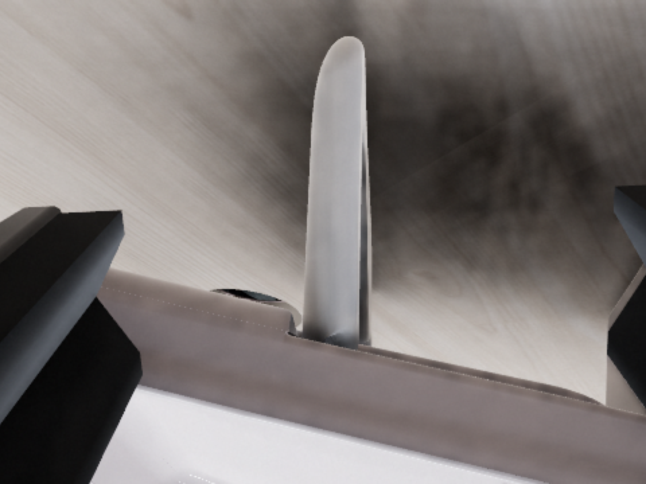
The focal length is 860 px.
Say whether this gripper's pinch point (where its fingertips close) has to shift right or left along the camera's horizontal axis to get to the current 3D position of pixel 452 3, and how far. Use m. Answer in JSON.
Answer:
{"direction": "right", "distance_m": 0.025}

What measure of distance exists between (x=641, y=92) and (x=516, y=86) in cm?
3.2

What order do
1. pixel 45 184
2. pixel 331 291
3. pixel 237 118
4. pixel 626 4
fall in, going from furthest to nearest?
pixel 45 184 > pixel 237 118 > pixel 626 4 > pixel 331 291

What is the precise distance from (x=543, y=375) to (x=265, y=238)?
0.174 meters

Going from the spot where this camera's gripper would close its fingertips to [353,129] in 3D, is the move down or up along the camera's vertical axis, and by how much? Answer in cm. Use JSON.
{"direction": "up", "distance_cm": 2.5}

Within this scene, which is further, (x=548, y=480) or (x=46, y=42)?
(x=46, y=42)

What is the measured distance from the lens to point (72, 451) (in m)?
0.083

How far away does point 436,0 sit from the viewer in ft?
0.667

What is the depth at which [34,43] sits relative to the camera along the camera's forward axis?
0.240m

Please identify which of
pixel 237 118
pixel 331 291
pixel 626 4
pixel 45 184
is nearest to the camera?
pixel 331 291

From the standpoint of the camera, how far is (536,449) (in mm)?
133

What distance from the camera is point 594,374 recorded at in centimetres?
41.3

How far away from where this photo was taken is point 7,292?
0.077 metres

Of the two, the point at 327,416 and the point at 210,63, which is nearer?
the point at 327,416

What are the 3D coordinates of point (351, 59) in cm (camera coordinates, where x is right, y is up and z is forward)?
(0.6, 3.7, 17.6)

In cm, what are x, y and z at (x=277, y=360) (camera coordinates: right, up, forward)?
(-0.7, -2.0, 14.3)

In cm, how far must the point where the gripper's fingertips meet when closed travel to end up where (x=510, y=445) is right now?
4.3

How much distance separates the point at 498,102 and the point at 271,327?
0.383 feet

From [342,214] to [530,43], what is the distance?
0.084 meters

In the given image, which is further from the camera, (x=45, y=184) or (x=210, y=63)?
(x=45, y=184)

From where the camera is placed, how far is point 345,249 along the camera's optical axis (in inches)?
6.12

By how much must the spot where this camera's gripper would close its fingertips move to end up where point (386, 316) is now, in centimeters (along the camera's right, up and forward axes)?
(2.3, -3.0, 27.3)

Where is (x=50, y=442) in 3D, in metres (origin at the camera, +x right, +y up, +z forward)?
(-0.026, -0.019, 0.081)

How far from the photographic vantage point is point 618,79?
8.64 inches

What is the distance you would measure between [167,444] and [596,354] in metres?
0.201

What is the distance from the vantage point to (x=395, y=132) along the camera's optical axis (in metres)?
0.254

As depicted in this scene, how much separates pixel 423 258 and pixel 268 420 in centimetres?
19.7
